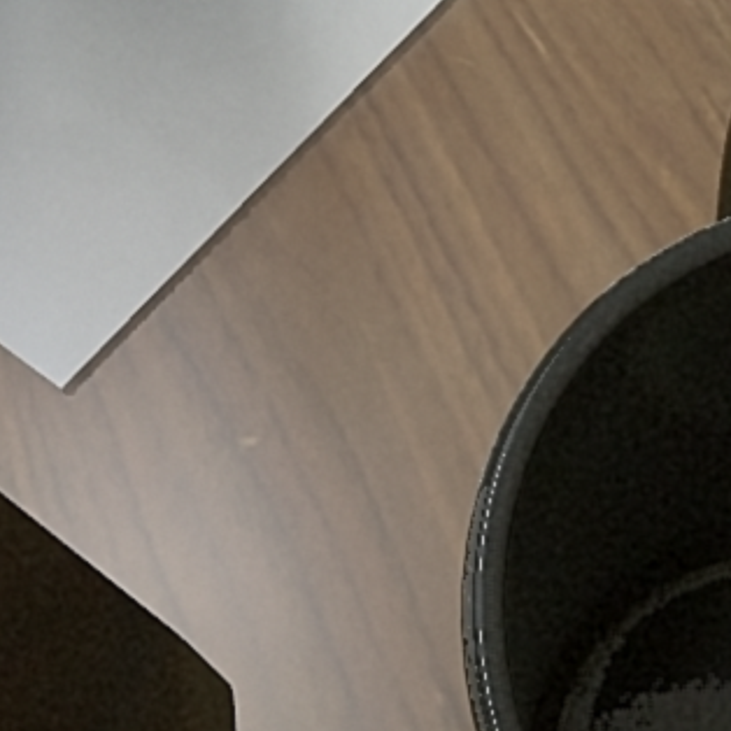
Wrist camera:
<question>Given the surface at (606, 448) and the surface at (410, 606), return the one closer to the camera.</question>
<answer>surface at (606, 448)</answer>
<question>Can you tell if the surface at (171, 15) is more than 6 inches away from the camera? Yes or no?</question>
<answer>Yes</answer>
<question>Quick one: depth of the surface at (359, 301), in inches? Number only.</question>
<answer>10.3</answer>
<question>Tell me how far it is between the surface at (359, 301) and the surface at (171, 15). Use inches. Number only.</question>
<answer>3.4</answer>
